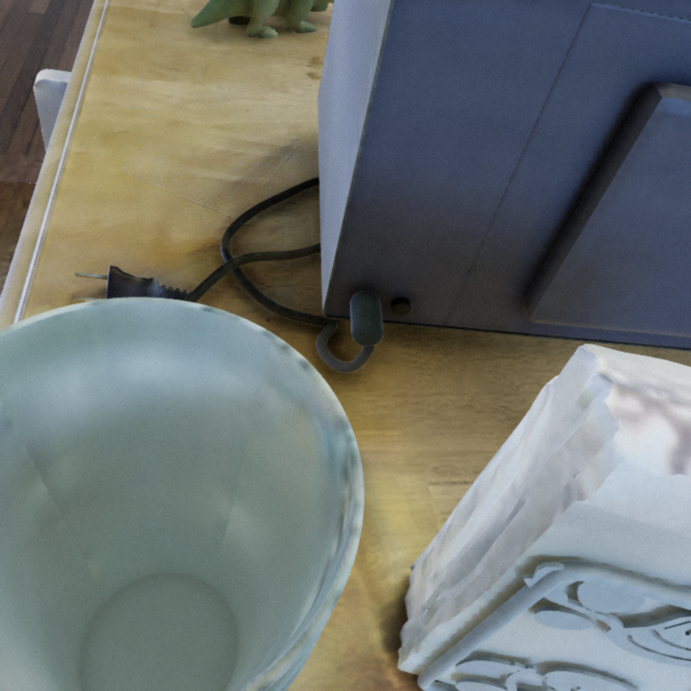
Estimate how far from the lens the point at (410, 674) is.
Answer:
9.8 inches
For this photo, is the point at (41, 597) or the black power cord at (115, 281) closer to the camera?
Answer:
the point at (41, 597)
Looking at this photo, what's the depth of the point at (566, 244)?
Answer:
11.3 inches
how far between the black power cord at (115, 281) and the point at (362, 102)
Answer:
6.3 inches
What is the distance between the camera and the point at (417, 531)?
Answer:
11.4 inches
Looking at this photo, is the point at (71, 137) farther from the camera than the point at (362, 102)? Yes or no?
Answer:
yes
